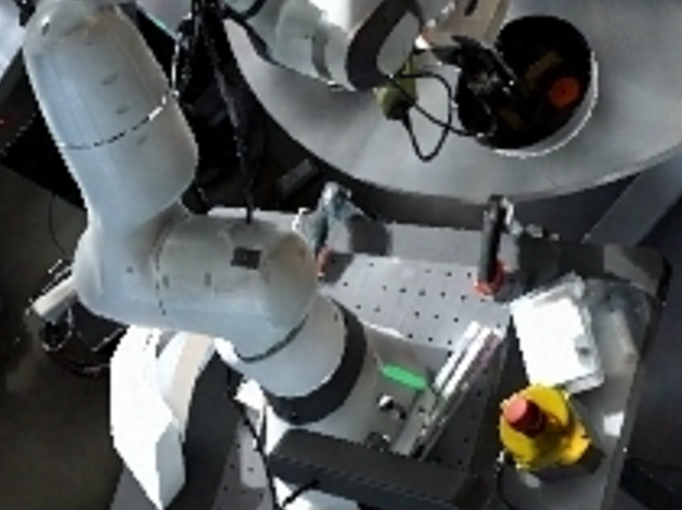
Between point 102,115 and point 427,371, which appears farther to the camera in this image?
point 427,371

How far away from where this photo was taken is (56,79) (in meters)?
1.544

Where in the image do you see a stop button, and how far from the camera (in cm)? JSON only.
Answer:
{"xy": [566, 449], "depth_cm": 181.4}

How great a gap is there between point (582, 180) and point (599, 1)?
23.0 cm

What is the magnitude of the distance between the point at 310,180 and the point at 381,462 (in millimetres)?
1992

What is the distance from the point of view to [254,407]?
6.810 ft

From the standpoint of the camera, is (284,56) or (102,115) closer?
(102,115)

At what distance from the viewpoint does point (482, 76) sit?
2.038 meters

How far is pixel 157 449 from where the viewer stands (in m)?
2.049

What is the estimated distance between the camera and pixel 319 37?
1.886 meters

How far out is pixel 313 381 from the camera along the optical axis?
1.835m

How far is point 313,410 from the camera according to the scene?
1861 millimetres

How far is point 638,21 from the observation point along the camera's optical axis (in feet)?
7.091

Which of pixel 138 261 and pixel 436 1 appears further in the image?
pixel 436 1

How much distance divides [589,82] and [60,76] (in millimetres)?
743

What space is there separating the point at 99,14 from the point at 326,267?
63.0cm

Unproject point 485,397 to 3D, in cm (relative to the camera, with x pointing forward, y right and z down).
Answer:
(193.6, 15.0, 14.9)

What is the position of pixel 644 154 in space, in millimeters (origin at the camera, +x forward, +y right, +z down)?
(2089, 338, -112)

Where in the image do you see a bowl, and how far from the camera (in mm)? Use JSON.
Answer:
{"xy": [517, 34], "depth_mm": 2183}
